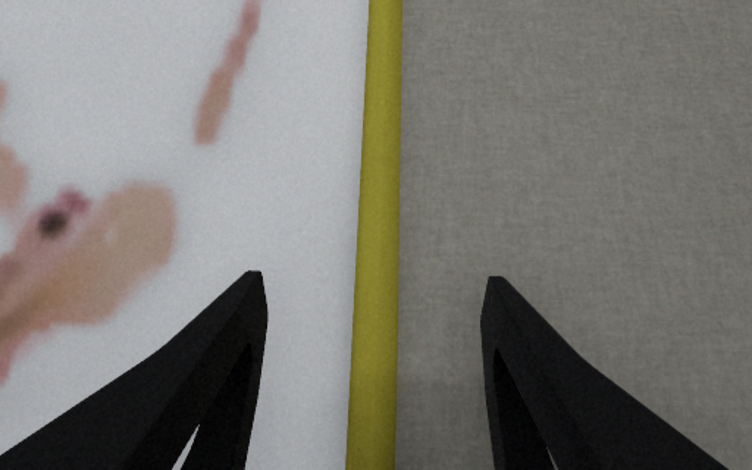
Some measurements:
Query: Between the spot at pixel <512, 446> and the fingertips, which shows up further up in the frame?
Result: The fingertips
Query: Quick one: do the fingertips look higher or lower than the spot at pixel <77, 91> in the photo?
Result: Lower
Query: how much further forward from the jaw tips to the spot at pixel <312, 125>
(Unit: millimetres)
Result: 73 mm
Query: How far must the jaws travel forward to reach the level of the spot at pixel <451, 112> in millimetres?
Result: 70 mm
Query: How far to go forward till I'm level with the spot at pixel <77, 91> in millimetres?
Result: 79 mm
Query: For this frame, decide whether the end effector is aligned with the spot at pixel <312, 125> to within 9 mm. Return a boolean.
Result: False
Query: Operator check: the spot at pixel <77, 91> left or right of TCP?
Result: Left
